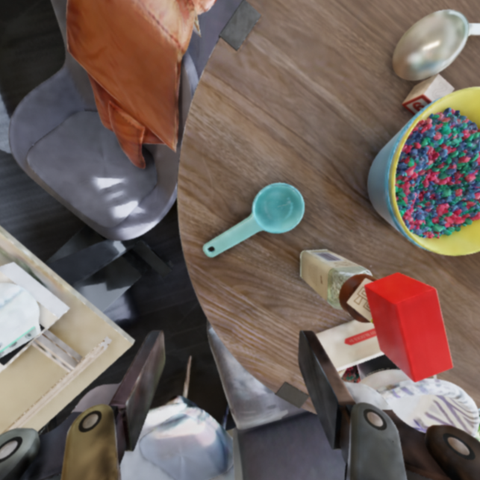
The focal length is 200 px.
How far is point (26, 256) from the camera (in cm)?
53.8
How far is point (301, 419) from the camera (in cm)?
108.5
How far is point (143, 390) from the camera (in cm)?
8.1
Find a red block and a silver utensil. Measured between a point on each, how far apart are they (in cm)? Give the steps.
Red block: pixel (399, 326), depth ~ 12.8 cm
Silver utensil: pixel (440, 29), depth ~ 21.6 cm
Gap across the image ~ 29.9 cm
Depth gap = 21.6 - 12.8 = 8.8 cm
Straight-line distance = sqrt(gap across the image**2 + depth gap**2) = sqrt(29.9**2 + 8.8**2) = 31.2 cm
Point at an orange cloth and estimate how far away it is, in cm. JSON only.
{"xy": [118, 14], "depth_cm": 43.7}
